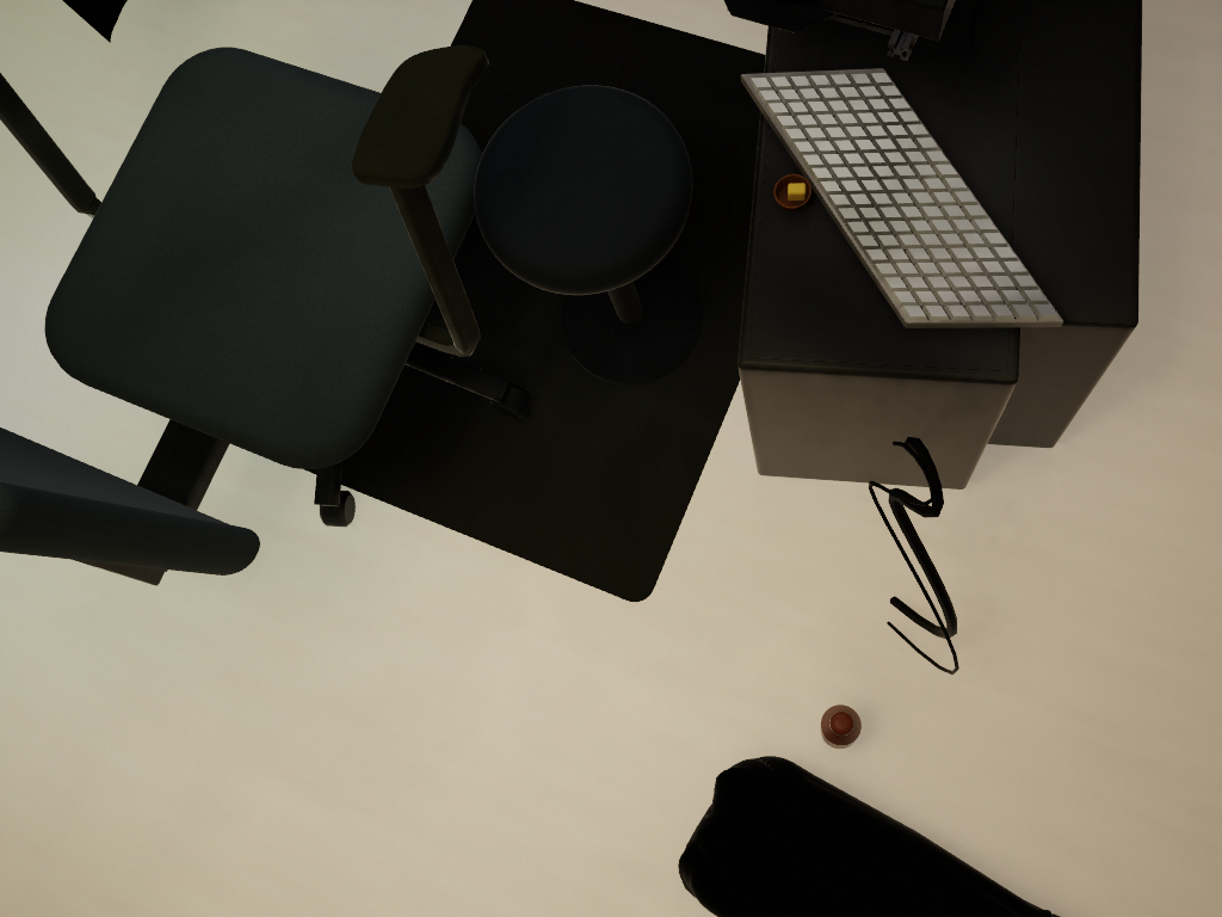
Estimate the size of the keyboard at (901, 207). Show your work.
Physical size: about 36.5 cm
Endpoints: (804, 71), (987, 328)
Size in the image = sqrt((987 - 804)^2 + (328 - 71)^2) = 315 px
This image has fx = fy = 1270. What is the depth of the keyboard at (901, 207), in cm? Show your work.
Distance from the camera = focal length * physical size / size in the image = 1270 * 36.5 / 315 = 147.2 cm
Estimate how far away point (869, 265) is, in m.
1.38
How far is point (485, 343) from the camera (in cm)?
200.1
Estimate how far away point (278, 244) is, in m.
1.61
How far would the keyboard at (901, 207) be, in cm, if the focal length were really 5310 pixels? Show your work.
Distance from the camera = focal length * physical size / size in the image = 5310 * 36.5 / 315 = 615.3 cm
